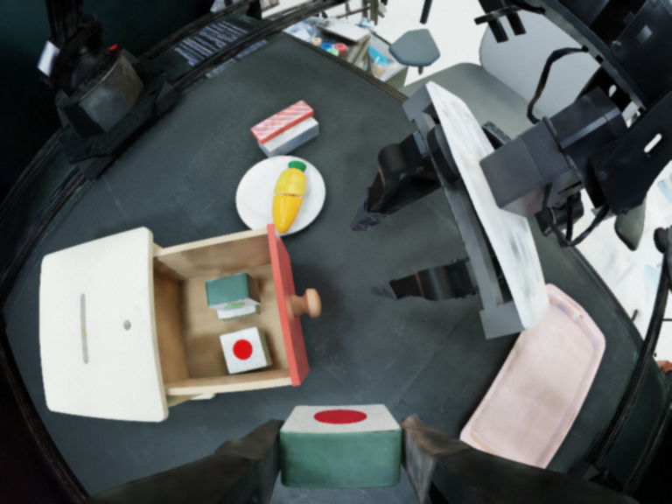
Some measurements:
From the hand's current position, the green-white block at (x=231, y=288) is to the left.
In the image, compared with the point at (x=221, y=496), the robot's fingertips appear higher.
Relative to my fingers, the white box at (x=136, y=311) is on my left.
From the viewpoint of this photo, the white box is 182 mm away.
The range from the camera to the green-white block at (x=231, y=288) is 221 mm.
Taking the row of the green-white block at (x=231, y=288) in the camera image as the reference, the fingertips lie below it.
